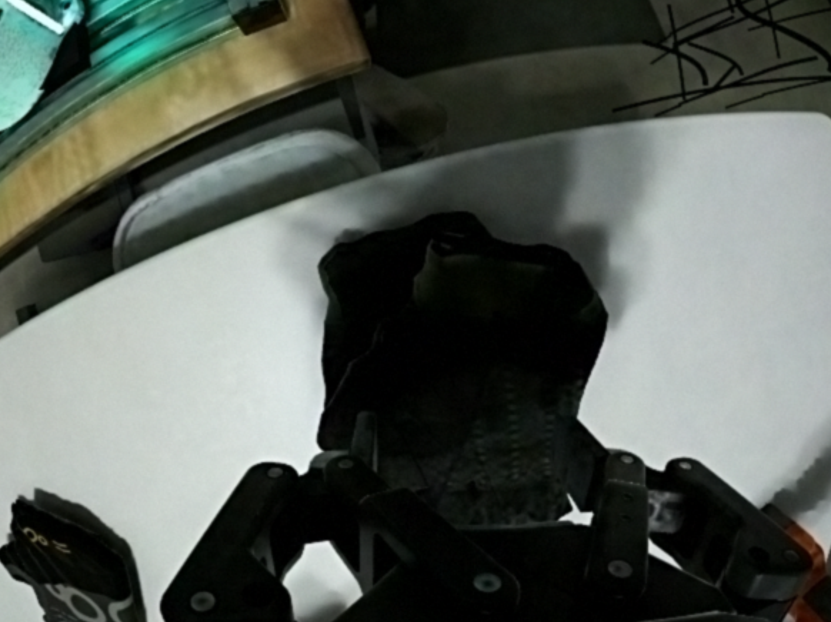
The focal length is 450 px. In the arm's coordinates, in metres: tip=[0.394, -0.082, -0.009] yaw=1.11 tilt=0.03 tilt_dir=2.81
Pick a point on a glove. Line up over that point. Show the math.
Glove: at (79, 604)
Where the gripper would land: (457, 408)
Offset right in the image ~ -0.276 m
Offset up in the image ~ -0.191 m
Image right, in the arm's axes = (cos(yaw), sin(yaw)) = (cos(1.11), sin(1.11)) = (0.445, 0.896)
Image up, in the arm's axes = (-sin(yaw), cos(yaw)) = (-0.896, 0.445)
Move = offset right * image right + offset up * image up = -0.276 * (0.445, 0.896) + (-0.191) * (-0.896, 0.445) = (0.048, -0.332) m
Goal = tip + move = (0.394, -0.082) + (0.048, -0.332) = (0.442, -0.414) m
Length of the move = sqrt(0.048**2 + (-0.332)**2) = 0.335 m
Lined up already (within 0.02 m)? 0.335 >= 0.02, so no
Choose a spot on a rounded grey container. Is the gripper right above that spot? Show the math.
Rounded grey container: at (351, 153)
Where the gripper would land: (457, 408)
Offset right in the image ~ -0.076 m
Offset up in the image ~ 0.173 m
Image right, in the arm's axes = (cos(yaw), sin(yaw)) = (cos(1.11), sin(1.11)) = (0.445, 0.896)
Image up, in the arm's axes = (-sin(yaw), cos(yaw)) = (-0.896, 0.445)
Move = offset right * image right + offset up * image up = -0.076 * (0.445, 0.896) + 0.173 * (-0.896, 0.445) = (-0.189, 0.009) m
Goal = tip + move = (0.394, -0.082) + (-0.189, 0.009) = (0.205, -0.073) m
Length of the move = sqrt((-0.189)**2 + 0.009**2) = 0.189 m
Lined up (within 0.02 m)? 0.189 >= 0.02, so no
